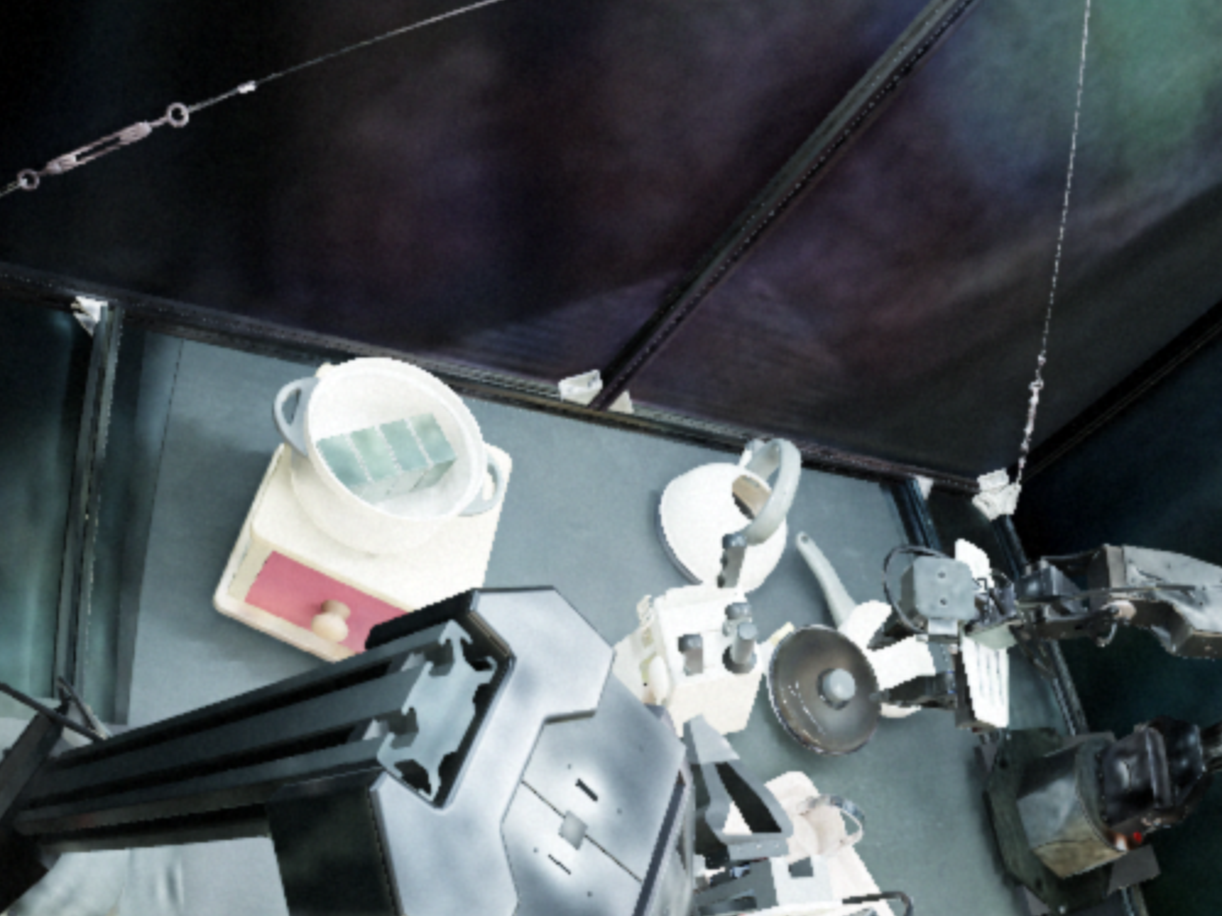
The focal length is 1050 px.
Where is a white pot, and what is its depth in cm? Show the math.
Location: (390, 520)
Endpoints: (339, 365), (427, 541)
Size in the image = sqrt((427 - 339)^2 + (541 - 365)^2) = 197 px
Physical size: about 12.0 cm
Depth = focal length * physical size / size in the image = 1050 * 12.0 / 197 = 64.0 cm
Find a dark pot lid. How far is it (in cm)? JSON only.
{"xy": [811, 689], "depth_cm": 85.0}
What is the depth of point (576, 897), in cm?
22.1
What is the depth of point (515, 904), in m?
0.203
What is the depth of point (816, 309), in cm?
92.5
